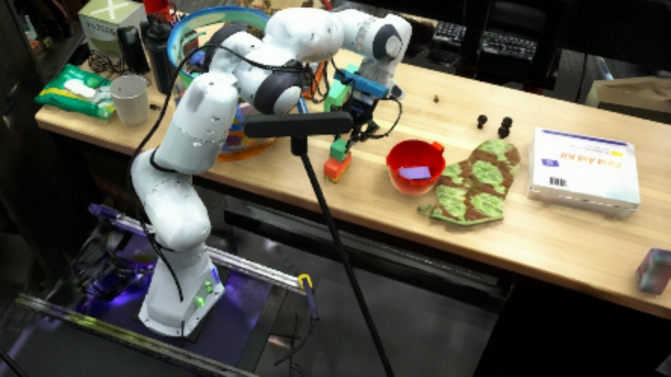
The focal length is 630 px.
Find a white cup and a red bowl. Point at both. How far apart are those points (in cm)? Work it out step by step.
White cup: pixel (127, 100), depth ≈ 166.5 cm
Red bowl: pixel (432, 155), depth ≈ 159.4 cm
Offset across the image ≈ 80.8 cm
Depth offset = 166.5 − 159.4 = 7.1 cm
Straight-line distance = √(offset across the image² + depth offset²) = √(80.8² + 7.1²) = 81.1 cm
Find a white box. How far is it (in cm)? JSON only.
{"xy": [600, 162], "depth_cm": 155.2}
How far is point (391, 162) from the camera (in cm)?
160.0
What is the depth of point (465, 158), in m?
1.654
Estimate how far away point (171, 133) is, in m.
1.188
